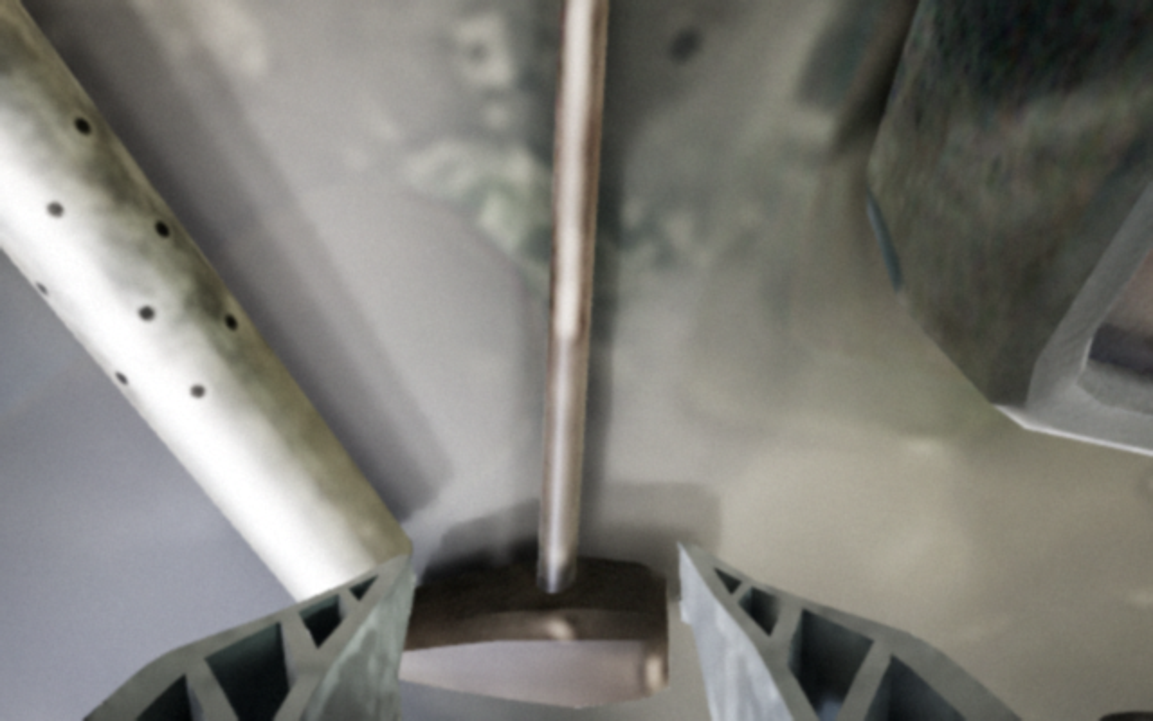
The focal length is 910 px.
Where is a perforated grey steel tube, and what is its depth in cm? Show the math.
Location: (199, 350)
Opposite edges: (94, 358), (215, 270)
Size in pixels = sqrt((215 - 94)^2 + (358 - 270)^2) = 150 px
Real size: about 2.3 cm
Distance from the camera = focal length * real size / size in pixels = 910 * 2.3 / 150 = 14.0 cm
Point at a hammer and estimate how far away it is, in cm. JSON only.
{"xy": [606, 606], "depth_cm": 16.8}
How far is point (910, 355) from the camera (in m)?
0.17
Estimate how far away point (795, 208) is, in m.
0.15
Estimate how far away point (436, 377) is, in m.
0.17
